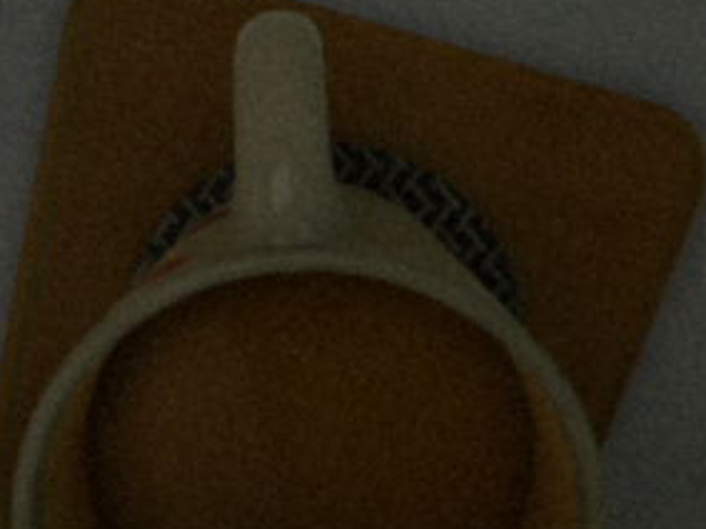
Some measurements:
Camera distance of the spot at pixel (515, 73)? No need to be exact. Spell it out. Eight inches.
How far off is the spot at pixel (13, 28) from whoever took this picture? No need to be exact. Spell it out. Eight inches.
Tell me how far into the scene the spot at pixel (662, 228) sits, measured from the camera. No need to be exact. Spell it out. Eight inches.
